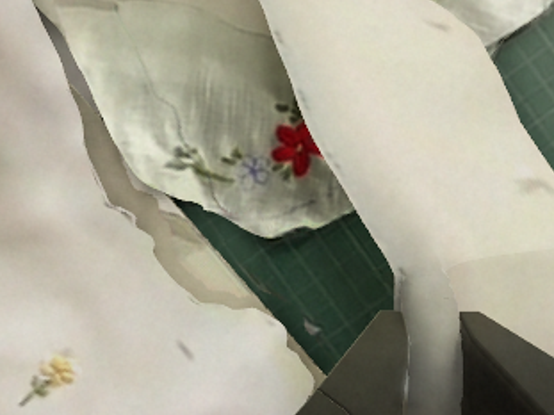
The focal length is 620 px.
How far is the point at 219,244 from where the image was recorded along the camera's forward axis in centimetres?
23.5

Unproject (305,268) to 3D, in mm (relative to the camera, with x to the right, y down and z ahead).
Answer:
(11, 23, 231)

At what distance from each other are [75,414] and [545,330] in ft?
0.554

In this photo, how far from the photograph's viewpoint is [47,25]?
24.4 cm

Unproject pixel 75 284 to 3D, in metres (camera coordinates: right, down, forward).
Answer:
(-0.073, 0.028, 0.234)

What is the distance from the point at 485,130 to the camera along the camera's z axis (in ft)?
0.628

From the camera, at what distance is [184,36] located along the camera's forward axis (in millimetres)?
233

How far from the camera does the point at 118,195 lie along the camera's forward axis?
236 millimetres

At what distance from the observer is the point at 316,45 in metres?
0.159

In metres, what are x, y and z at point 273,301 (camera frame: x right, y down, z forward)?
(-0.001, 0.036, 0.232)

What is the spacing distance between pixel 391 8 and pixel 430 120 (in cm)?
5.0

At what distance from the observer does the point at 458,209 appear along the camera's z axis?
0.502 feet

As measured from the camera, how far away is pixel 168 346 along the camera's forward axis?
23.0 centimetres

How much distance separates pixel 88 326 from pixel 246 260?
6.3cm

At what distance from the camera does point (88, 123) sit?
23.8 cm

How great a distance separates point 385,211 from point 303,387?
11.6 cm
